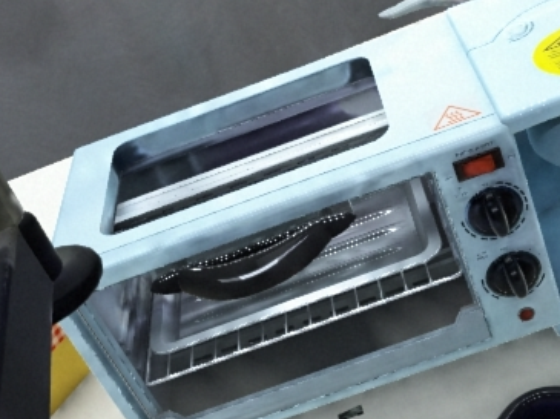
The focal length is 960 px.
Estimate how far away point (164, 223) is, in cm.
61.8
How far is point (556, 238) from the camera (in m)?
0.74
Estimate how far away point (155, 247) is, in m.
0.60
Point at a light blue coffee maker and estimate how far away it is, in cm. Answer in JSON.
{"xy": [384, 163], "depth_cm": 59.3}
